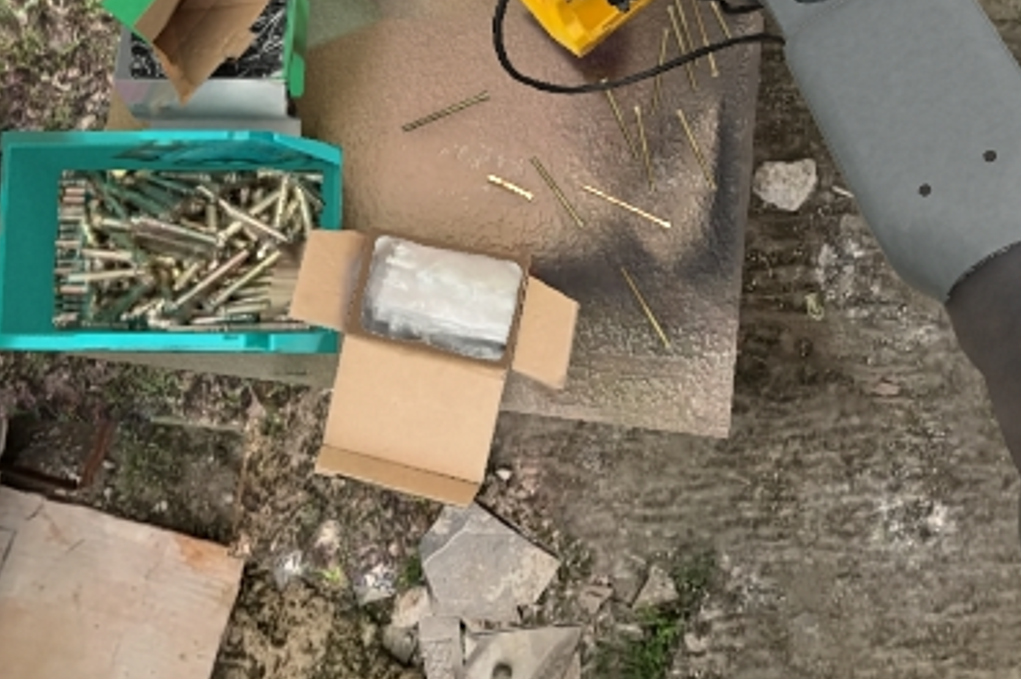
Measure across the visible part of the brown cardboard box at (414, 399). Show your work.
Physical span ≈ 19.1 cm
Endpoints: (395, 492), (449, 241)
Span in pixels = √((449 − 395)² + (492 − 241)²) = 257 px
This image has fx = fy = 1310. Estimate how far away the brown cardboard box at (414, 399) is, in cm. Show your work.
Distance from the camera = focal length × physical span ÷ span in pixels = 1310 × 19.1 ÷ 257 = 97.4 cm
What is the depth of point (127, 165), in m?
1.02
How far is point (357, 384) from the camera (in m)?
0.97
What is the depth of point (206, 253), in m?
1.02
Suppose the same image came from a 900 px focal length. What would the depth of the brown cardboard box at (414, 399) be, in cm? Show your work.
Distance from the camera = focal length × physical span ÷ span in pixels = 900 × 19.1 ÷ 257 = 66.9 cm
